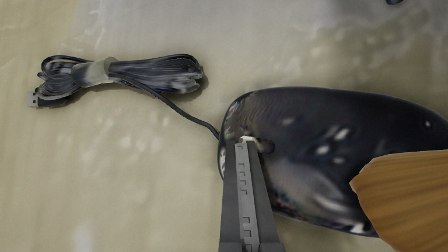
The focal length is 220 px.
Question: right of the claw: the spot at pixel <165, 75>? Return a boolean.
Answer: False

Question: What's the sideways correction so the jaws line up with the spot at pixel <108, 193>? Answer in mm.
Answer: left 84

Question: With respect to the gripper, is the spot at pixel <195, 31> located on the left or on the right?
Answer: left

Question: With 9 millimeters more along my pointing direction, would I still be short of the spot at pixel <108, 193>? Return a boolean.
Answer: True

Question: Tell me how far into the scene the spot at pixel <165, 75> sits, measured from the camera. Answer in mm. Digits only.
Answer: 126

Question: How far forward along the gripper's pointing direction does the spot at pixel <195, 31> sit relative to the gripper's fingertips? Answer in mm. Digits only.
Answer: 79

